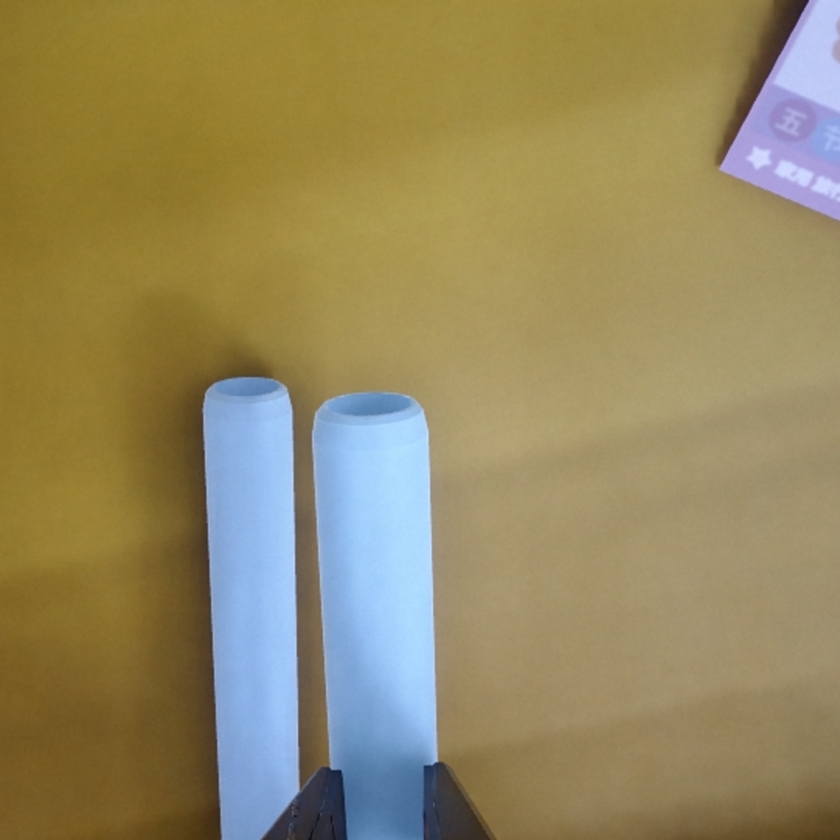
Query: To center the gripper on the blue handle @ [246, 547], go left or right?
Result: left
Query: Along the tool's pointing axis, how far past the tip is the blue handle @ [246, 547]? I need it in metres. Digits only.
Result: 0.041
